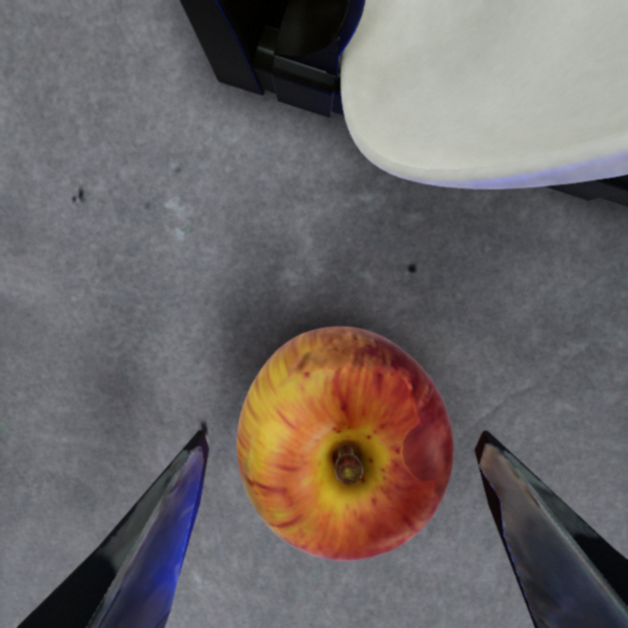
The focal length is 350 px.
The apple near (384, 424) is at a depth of 9.6 cm.
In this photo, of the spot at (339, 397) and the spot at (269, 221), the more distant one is the spot at (269, 221).
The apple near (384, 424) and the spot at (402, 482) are 1.8 cm apart.
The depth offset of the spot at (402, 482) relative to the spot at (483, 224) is -5.2 cm.
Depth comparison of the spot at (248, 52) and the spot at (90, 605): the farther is the spot at (248, 52).
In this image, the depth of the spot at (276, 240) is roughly 15.1 cm.
